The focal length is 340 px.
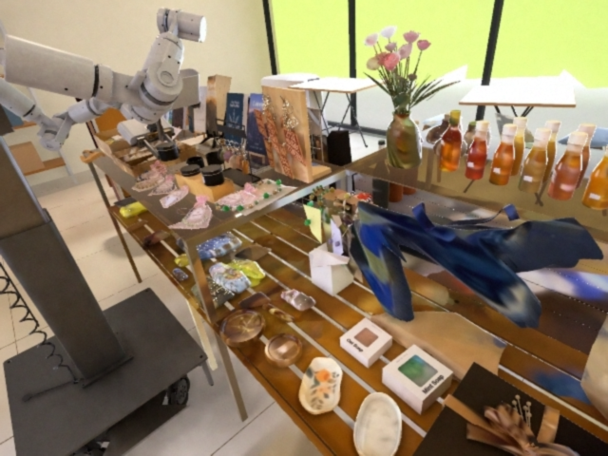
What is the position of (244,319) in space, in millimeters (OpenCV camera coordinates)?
(-177, 274, 1017)

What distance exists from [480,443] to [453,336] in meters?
0.283

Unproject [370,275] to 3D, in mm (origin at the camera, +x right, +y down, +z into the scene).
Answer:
(185, 134, 952)

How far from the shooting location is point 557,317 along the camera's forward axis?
0.933m

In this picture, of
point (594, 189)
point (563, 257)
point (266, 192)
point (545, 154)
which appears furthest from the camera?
point (266, 192)

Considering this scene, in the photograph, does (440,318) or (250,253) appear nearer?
(440,318)

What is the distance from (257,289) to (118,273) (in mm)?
1520

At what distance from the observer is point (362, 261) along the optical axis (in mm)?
965

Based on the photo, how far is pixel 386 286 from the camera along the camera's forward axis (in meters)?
0.888

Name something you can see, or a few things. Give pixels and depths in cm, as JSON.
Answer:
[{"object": "vase", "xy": [404, 128], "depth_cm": 107.8}, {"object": "bottle", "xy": [569, 170], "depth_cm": 83.5}, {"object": "pink pouch", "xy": [196, 219], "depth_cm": 92.7}, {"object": "pale blue packet", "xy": [223, 272], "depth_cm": 119.5}, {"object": "blue green cloth", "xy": [373, 235], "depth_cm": 85.4}]

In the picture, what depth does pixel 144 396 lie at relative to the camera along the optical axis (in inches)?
43.70

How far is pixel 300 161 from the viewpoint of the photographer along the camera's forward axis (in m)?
1.054

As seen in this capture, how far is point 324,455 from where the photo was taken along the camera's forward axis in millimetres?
691

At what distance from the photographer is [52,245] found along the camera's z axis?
969 mm

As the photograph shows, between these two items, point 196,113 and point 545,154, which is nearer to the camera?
point 545,154

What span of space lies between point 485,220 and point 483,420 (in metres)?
0.445

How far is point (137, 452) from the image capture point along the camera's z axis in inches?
49.05

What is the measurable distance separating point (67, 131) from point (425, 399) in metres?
1.463
